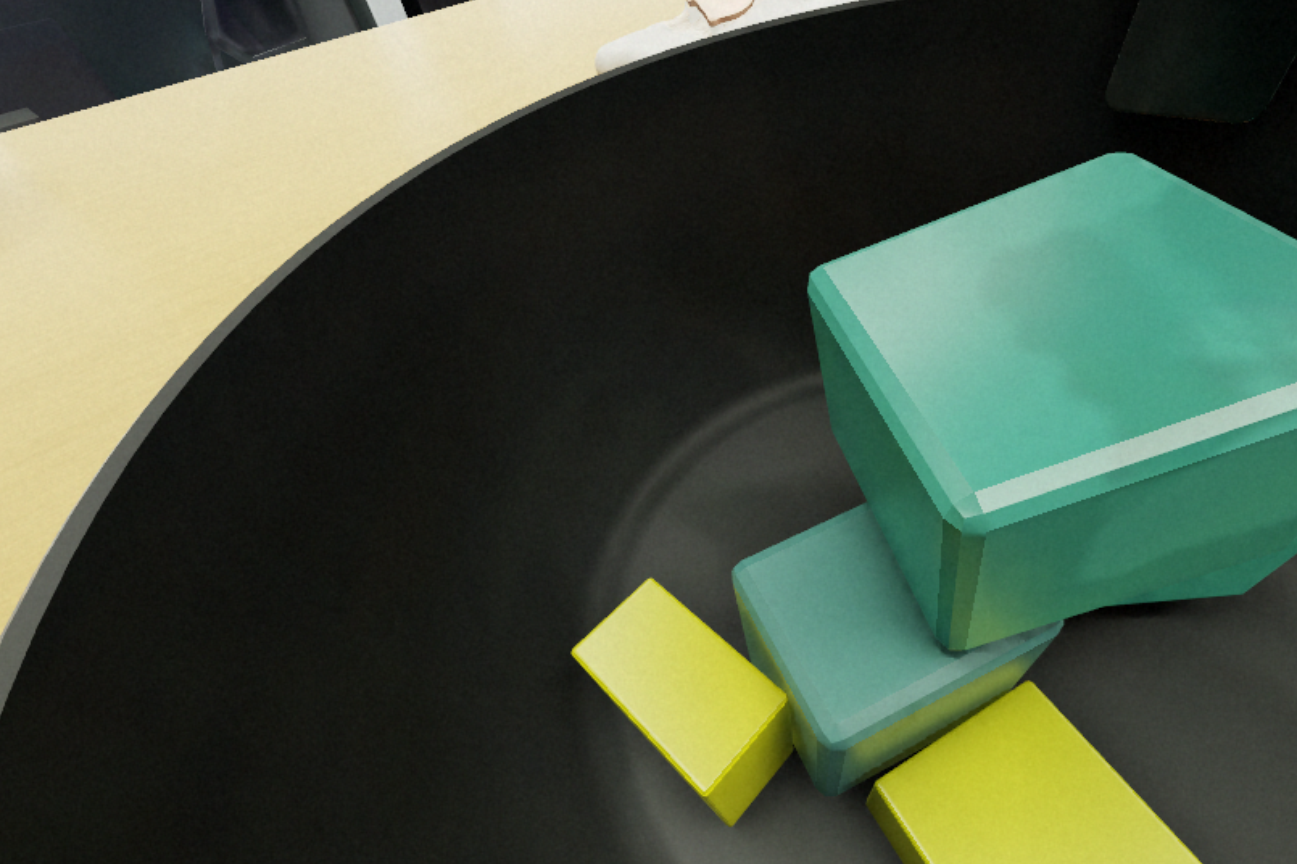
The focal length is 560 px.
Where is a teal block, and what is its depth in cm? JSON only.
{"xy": [1085, 445], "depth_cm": 4.0}
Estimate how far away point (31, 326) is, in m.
0.220
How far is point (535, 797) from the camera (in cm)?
7.7
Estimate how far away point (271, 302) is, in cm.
6.2
